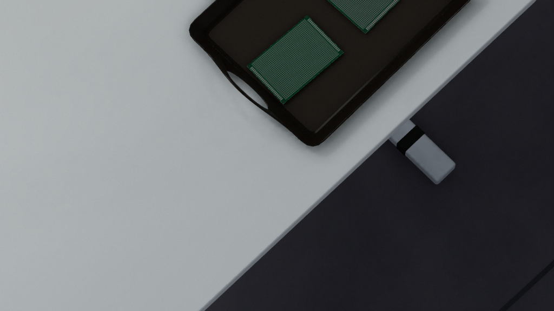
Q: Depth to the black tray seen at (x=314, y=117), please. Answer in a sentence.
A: Looking through the camera, the black tray seen at (x=314, y=117) is about 2.43 meters away.
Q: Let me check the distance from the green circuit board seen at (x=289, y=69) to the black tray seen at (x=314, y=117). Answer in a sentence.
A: Taking depth into account, the green circuit board seen at (x=289, y=69) and the black tray seen at (x=314, y=117) are 0.08 meters apart.
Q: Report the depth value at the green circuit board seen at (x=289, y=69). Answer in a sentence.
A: The depth of the green circuit board seen at (x=289, y=69) is 2.44 meters.
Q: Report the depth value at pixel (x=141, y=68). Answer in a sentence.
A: Seen from the camera, pixel (x=141, y=68) lies at a depth of 2.46 meters.
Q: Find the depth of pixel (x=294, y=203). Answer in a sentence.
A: From where the picture was taken, pixel (x=294, y=203) is about 2.39 meters away.
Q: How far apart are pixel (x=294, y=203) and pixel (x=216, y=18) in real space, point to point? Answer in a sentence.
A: Taking depth into account, pixel (x=294, y=203) and pixel (x=216, y=18) are 0.31 meters apart.
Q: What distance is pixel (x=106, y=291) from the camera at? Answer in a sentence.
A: The camera sees pixel (x=106, y=291) at a depth of 2.36 meters.
